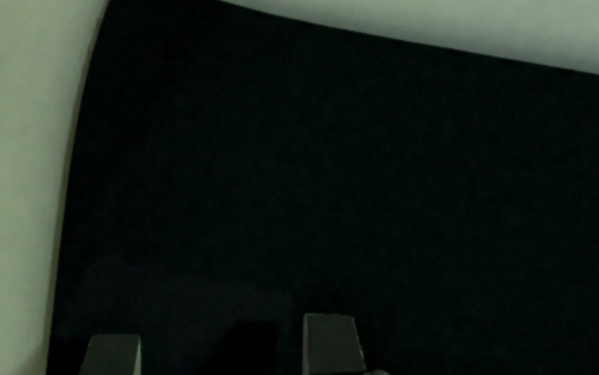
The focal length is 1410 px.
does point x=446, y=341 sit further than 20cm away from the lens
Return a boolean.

true

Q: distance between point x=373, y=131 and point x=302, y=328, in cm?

4.1cm

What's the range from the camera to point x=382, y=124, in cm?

23.0cm

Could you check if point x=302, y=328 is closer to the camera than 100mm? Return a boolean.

false

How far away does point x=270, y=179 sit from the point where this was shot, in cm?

23.4cm

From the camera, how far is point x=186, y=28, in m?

0.220m

